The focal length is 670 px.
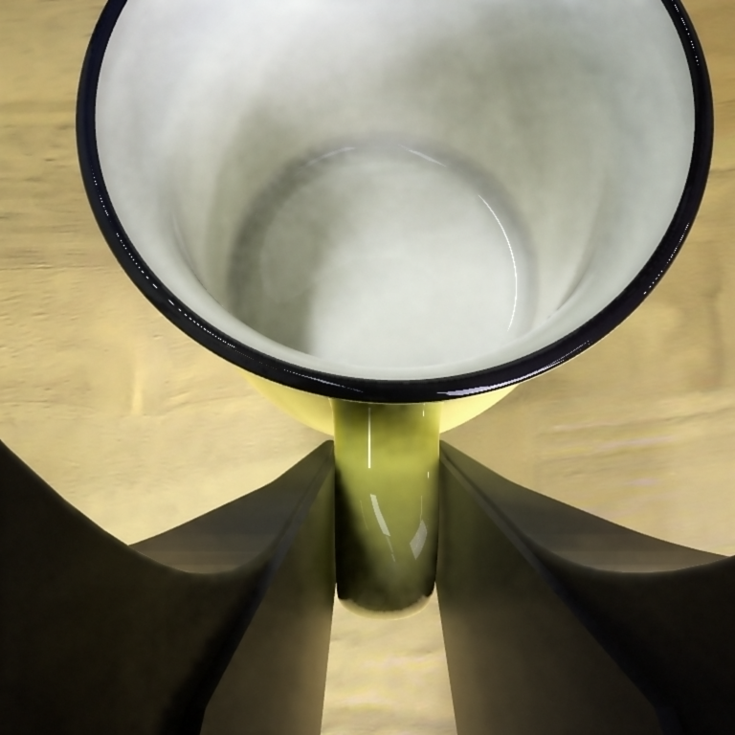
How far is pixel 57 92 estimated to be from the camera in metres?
0.231

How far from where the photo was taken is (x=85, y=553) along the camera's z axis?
0.021 m

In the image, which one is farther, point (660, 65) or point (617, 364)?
point (617, 364)

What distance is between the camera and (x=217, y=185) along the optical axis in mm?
153

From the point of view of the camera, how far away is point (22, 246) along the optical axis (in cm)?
22.6

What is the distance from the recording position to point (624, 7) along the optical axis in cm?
11.0

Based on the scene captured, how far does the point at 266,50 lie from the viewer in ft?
0.450

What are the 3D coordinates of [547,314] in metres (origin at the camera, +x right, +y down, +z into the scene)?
(0.040, -0.012, 0.149)

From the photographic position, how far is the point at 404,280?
0.565 ft

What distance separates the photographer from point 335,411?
103 mm

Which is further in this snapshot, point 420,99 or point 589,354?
point 589,354

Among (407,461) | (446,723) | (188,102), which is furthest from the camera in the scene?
(446,723)

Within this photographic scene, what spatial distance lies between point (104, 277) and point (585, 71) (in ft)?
0.544

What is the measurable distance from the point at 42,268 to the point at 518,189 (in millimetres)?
158

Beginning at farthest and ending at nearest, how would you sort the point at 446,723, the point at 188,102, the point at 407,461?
the point at 446,723, the point at 188,102, the point at 407,461

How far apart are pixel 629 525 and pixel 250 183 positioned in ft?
0.521

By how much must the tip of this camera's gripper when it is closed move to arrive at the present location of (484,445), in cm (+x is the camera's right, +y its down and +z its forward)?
(3.6, 0.9, 9.6)

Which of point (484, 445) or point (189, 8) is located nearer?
point (189, 8)

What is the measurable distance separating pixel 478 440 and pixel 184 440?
0.317 feet

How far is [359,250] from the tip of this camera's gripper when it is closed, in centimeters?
6.9

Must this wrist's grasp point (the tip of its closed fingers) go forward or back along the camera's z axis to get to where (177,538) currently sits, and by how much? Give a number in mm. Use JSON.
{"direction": "back", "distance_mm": 65}

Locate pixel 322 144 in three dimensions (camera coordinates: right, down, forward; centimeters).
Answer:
(-1.2, -5.9, 17.7)

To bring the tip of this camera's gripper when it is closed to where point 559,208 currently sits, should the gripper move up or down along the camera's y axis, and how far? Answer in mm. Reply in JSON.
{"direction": "up", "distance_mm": 53}

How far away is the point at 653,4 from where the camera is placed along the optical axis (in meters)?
0.107

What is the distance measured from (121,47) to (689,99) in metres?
0.088

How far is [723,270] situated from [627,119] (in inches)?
5.37

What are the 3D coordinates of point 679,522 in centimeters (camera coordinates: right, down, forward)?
(10.2, 5.0, 21.8)
